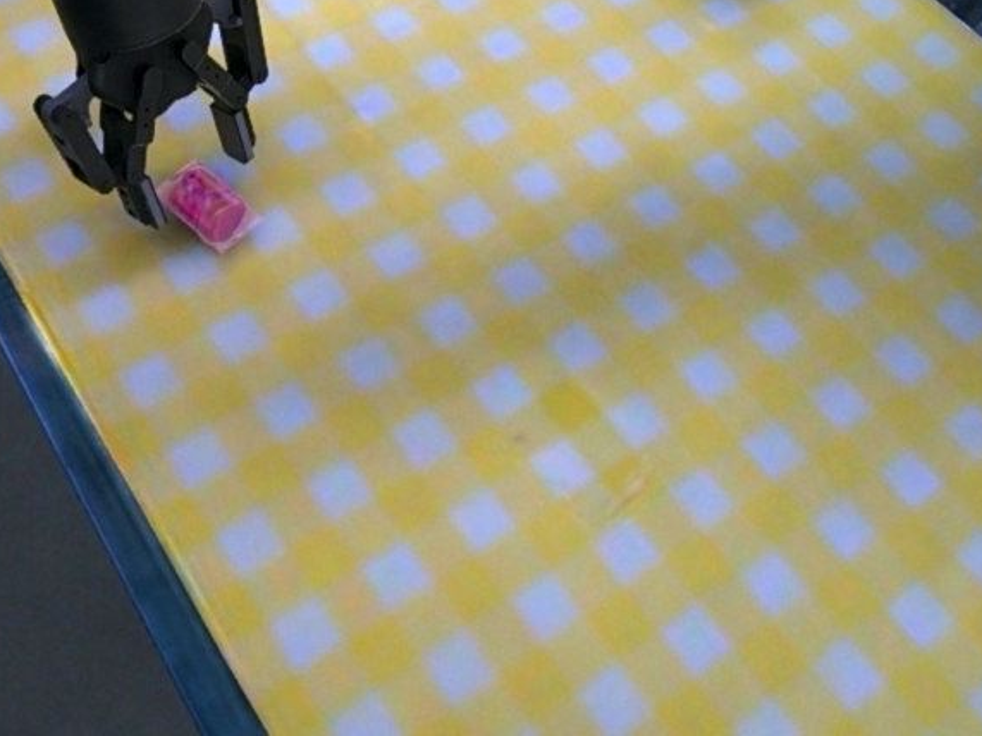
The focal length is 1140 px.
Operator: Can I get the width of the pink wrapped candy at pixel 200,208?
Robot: About 3 centimeters, judging by the image.
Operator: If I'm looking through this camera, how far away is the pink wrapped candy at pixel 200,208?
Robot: Its depth is about 67 centimeters.
